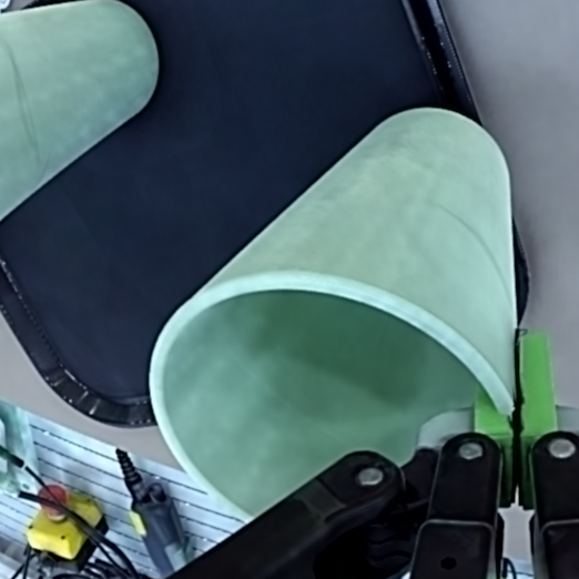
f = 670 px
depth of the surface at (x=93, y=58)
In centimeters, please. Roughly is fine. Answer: 27 cm
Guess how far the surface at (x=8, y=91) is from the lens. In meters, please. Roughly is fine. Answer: 0.22 m
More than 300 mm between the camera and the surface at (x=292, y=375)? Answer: No
